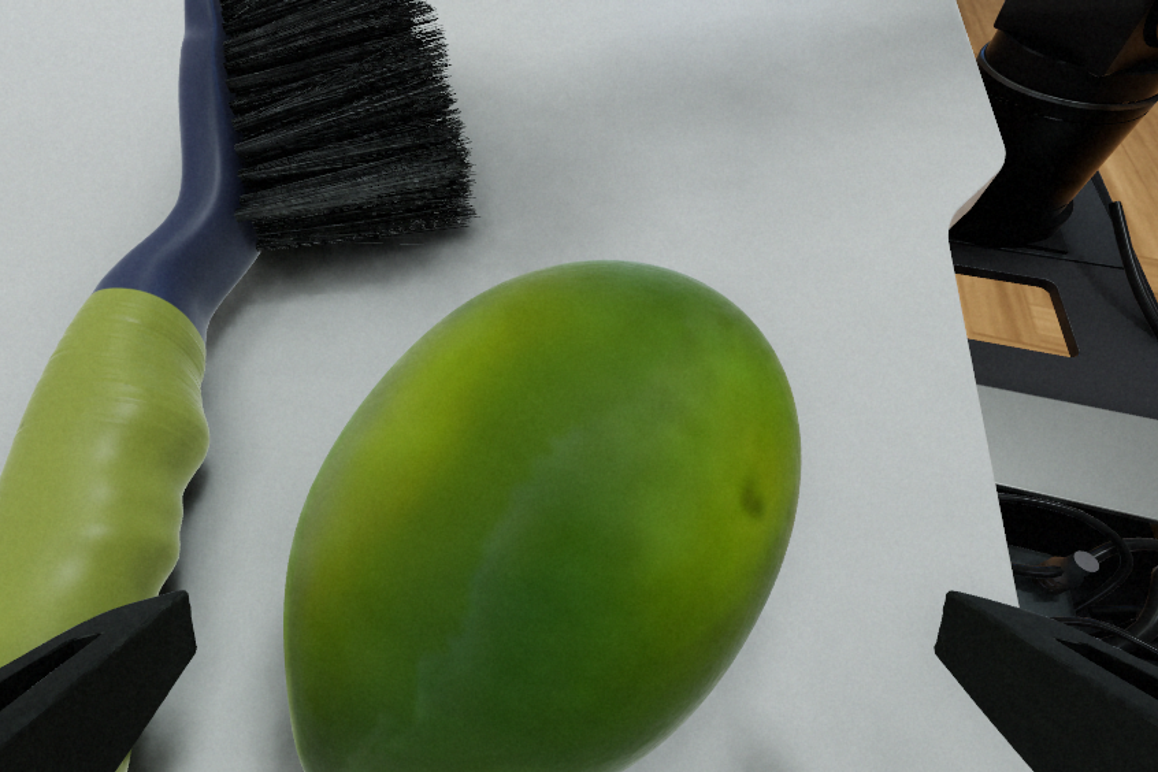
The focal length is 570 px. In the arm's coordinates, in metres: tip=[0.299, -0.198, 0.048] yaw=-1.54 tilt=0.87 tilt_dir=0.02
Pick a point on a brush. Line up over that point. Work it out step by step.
Brush: at (103, 503)
Spot straight below the gripper: (550, 683)
Gap right in the picture: about -0.072 m
Gap up in the picture: about 0.022 m
Picture right, in the arm's axes = (cos(yaw), sin(yaw)) = (cos(-1.54), sin(-1.54)) = (0.031, -1.000)
Picture up, in the arm's axes = (-sin(yaw), cos(yaw)) = (1.000, 0.031)
Move = gap right * picture right + gap up * picture up = -0.072 * (0.031, -1.000) + 0.022 * (1.000, 0.031) = (0.020, 0.073) m
New position = tip + move = (0.299, -0.198) + (0.020, 0.073) = (0.319, -0.125) m
Distance to move = sqrt(0.020^2 + 0.073^2) = 0.076 m
Already lined up (within 0.02 m)? 0.076 >= 0.02, so no
